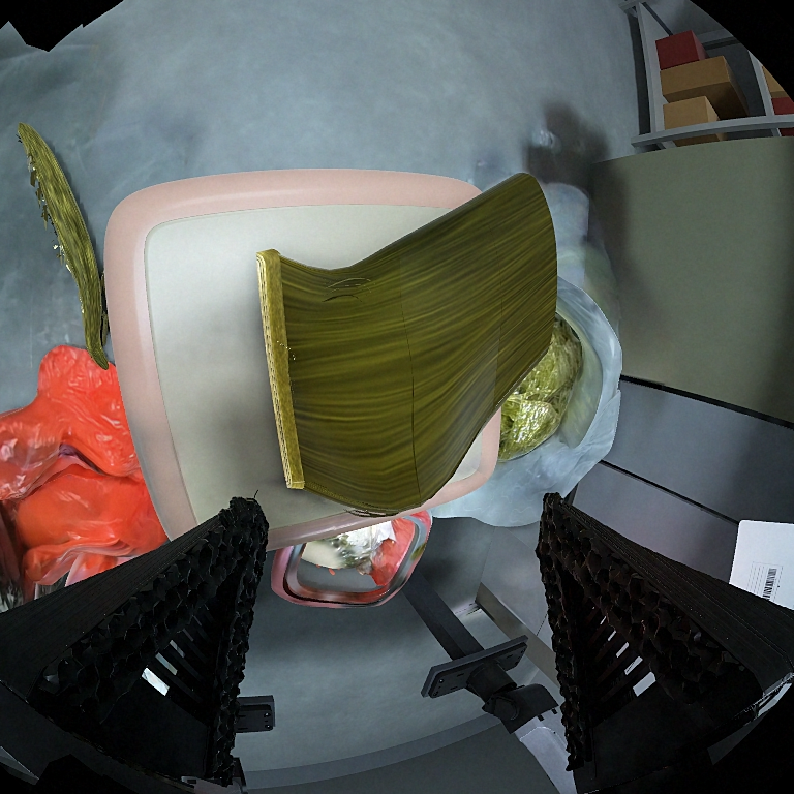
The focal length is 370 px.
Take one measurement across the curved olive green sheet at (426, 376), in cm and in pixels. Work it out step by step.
Physical span ≈ 12.3 cm
Edges: (387, 246), (455, 470)
Span in the image = sqrt((455 - 387)^2 + (470 - 246)^2) = 234 px
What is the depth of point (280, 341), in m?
0.18
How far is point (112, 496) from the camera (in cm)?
46.1
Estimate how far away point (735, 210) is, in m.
0.51
